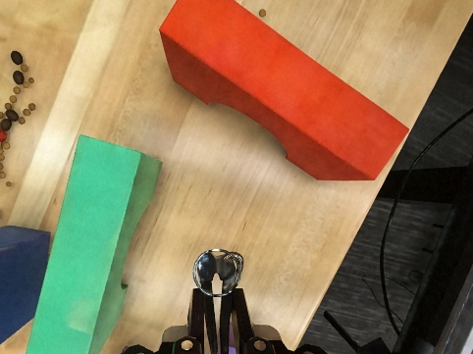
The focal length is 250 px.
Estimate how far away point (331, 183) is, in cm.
22.4
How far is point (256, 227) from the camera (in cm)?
22.7
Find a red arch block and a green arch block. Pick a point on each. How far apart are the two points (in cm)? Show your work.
Red arch block: pixel (271, 67), depth ≈ 14.1 cm
Green arch block: pixel (81, 308), depth ≈ 15.2 cm
Gap in the image plane ≈ 17.7 cm
Depth gap = 15.2 − 14.1 = 1.1 cm
Straight-line distance = √(gap in the image plane² + depth gap²) = √(17.7² + 1.1²) = 17.7 cm
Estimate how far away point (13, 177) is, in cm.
21.7
